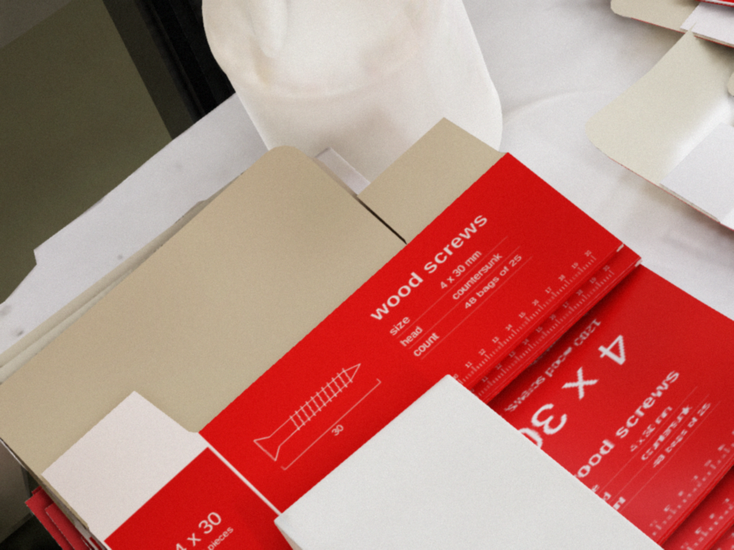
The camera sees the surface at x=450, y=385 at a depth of 1.31 meters.
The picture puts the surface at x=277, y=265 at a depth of 1.41 meters.
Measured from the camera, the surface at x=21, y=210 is 3.00 meters away.
